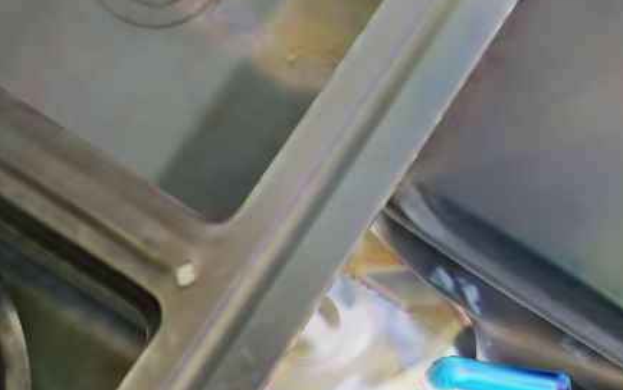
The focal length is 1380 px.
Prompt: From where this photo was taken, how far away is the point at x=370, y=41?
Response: 86.7cm or so.

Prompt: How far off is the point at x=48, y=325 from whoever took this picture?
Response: 105.5cm, roughly.

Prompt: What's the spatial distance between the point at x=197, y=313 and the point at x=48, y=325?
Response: Somewhere around 26.4cm.

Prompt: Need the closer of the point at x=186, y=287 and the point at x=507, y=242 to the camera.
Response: The nearer one is the point at x=186, y=287.

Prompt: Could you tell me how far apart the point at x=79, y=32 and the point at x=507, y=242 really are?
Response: Around 37.7cm, point to point.

